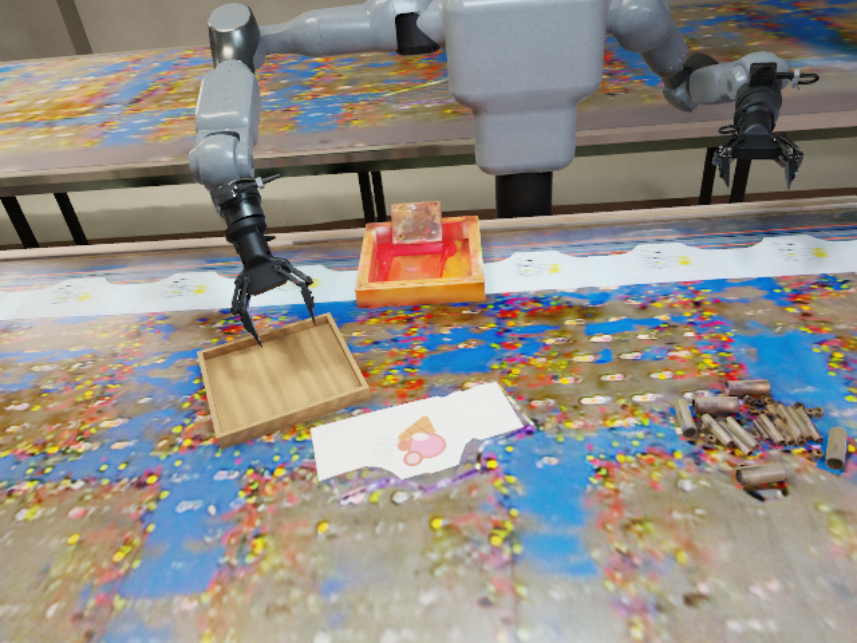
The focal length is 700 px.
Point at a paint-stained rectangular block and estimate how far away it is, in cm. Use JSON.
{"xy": [407, 229], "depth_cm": 145.3}
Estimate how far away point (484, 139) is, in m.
1.459
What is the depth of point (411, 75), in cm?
243.2
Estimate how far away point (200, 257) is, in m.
1.526
